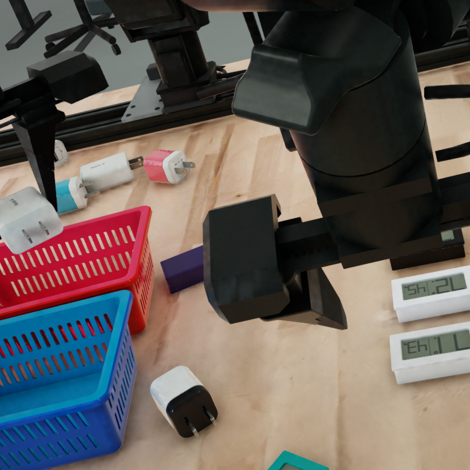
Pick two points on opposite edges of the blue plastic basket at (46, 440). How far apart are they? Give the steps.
Physical span ~ 11.1 cm
Edge pixels: (65, 303), (65, 464)
Span in the image = 464 - 303 = 161 px
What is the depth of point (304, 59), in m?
0.264
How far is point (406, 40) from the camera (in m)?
0.291
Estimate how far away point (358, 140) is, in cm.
30.2
